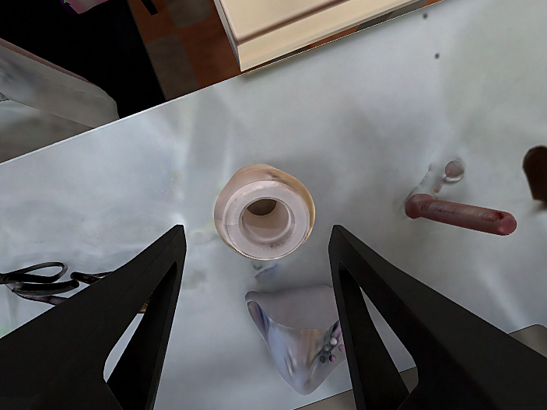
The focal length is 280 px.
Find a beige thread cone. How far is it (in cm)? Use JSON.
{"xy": [264, 207], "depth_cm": 14.6}
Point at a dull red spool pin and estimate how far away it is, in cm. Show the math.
Position in the image: (426, 210)
Edges: (405, 203), (516, 224)
Span in pixels = √((516 − 405)² + (224 − 203)²) = 113 px
Physical span ≈ 7.0 cm
Depth = focal length × physical span / span in pixels = 280 × 7.0 / 113 = 17.3 cm
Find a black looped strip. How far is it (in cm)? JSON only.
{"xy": [33, 290], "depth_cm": 16.4}
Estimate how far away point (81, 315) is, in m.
0.06
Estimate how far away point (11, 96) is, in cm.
27.1
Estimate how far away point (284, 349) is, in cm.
16.9
